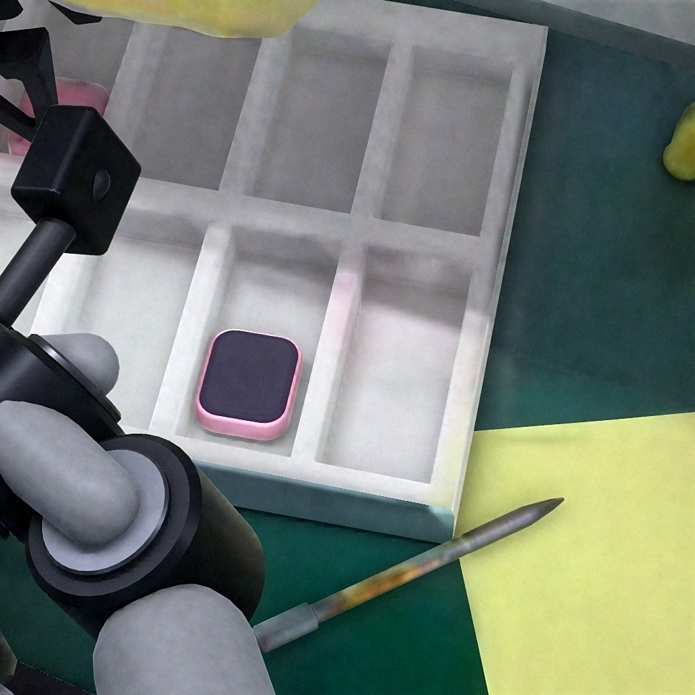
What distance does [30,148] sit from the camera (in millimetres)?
1027

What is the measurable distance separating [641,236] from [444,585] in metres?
0.214

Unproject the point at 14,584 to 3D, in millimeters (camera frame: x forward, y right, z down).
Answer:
(1189, -141, 101)

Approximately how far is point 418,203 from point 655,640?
0.252 metres

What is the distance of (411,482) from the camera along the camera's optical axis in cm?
119.1

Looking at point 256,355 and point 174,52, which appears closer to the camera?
point 256,355

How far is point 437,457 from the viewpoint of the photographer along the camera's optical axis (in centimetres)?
120.1

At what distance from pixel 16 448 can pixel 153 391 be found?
0.340 metres

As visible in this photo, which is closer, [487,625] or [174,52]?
[487,625]

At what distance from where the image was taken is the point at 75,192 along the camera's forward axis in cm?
101.9

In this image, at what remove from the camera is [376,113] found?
52.00 inches

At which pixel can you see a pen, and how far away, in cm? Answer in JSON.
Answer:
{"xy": [508, 524], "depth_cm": 120.0}

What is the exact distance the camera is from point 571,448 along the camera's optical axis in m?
1.236

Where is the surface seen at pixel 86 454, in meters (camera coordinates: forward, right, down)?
(0.896, -0.083, 0.034)

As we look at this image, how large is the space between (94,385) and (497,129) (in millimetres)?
456

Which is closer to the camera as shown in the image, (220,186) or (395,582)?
(395,582)

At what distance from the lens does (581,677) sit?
116.6 centimetres

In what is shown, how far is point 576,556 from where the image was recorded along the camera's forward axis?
1202 millimetres
